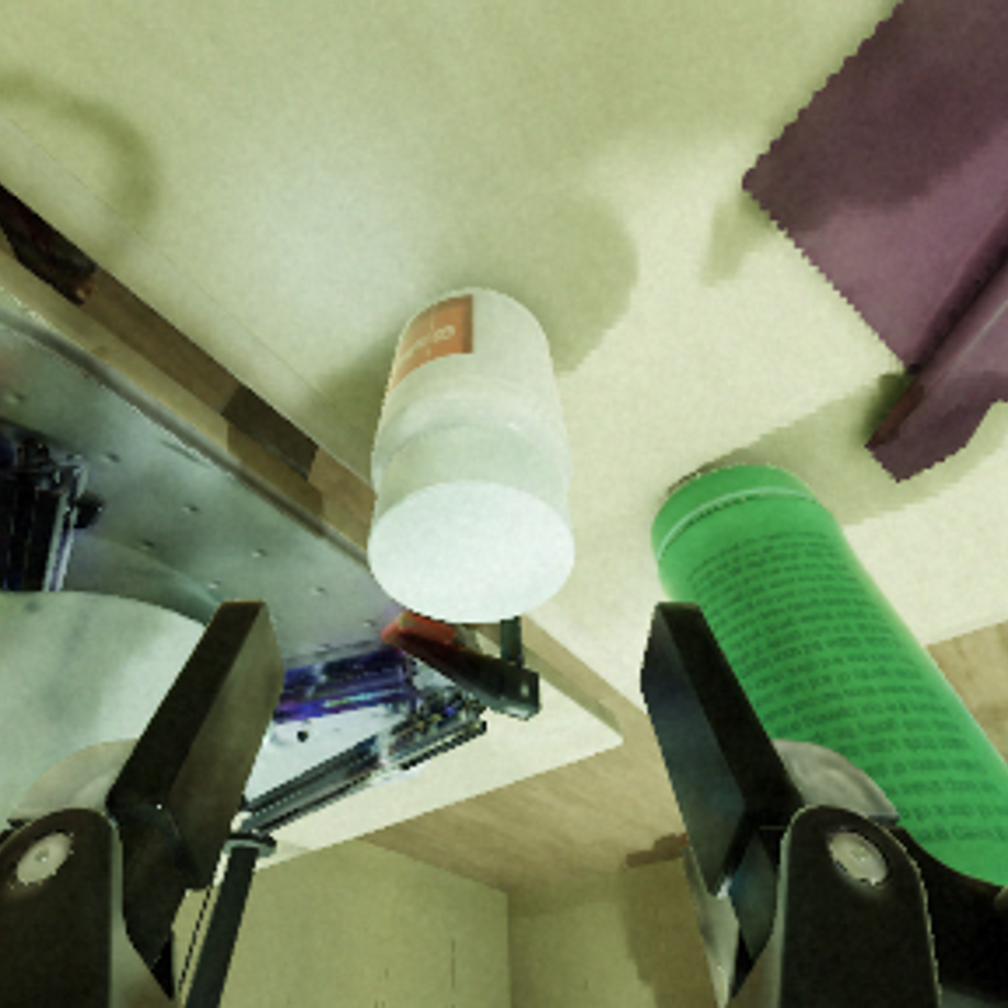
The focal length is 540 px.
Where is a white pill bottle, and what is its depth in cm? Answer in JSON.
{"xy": [488, 376], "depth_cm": 12.4}
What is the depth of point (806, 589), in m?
0.161
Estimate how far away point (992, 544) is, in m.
0.242
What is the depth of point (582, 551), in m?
0.246
